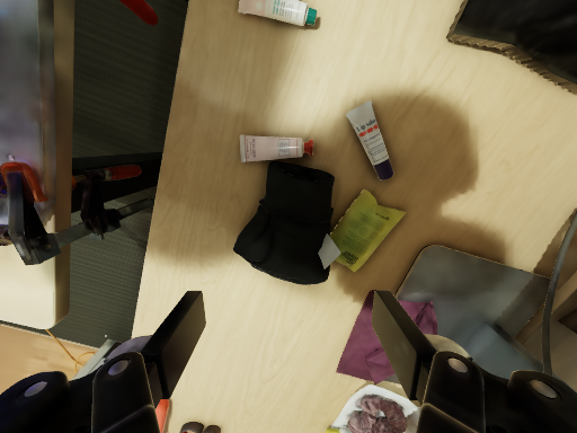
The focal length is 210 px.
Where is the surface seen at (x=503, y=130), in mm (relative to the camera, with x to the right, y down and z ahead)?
(236, -95, 234)

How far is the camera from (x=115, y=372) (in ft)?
0.20

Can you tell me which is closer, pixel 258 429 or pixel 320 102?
pixel 320 102

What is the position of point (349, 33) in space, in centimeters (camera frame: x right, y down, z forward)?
(6.0, -17.8, 20.7)

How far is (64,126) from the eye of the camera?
24.8cm

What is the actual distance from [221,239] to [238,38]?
220 millimetres

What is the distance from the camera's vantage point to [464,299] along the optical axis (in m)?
0.30

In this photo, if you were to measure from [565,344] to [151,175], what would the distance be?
0.85m

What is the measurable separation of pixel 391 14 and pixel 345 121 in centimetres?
10.0

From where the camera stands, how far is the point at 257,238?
0.24 meters

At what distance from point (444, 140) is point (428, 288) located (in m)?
0.19

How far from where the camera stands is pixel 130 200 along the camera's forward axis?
1050 mm

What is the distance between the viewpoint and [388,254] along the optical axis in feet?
0.93

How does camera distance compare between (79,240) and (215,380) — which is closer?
(215,380)

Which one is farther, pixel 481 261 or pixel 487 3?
pixel 481 261

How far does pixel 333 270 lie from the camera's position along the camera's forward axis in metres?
0.29

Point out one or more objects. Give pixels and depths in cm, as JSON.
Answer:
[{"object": "white tube", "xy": [367, 124], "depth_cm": 22.2}, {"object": "black pouch", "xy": [280, 226], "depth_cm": 23.5}, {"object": "yellow green packet", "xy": [369, 224], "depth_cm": 25.0}, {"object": "purple scrunchie", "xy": [393, 415], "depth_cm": 35.7}, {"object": "pink tube", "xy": [292, 147], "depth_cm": 22.4}]

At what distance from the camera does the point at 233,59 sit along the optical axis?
8.43 inches
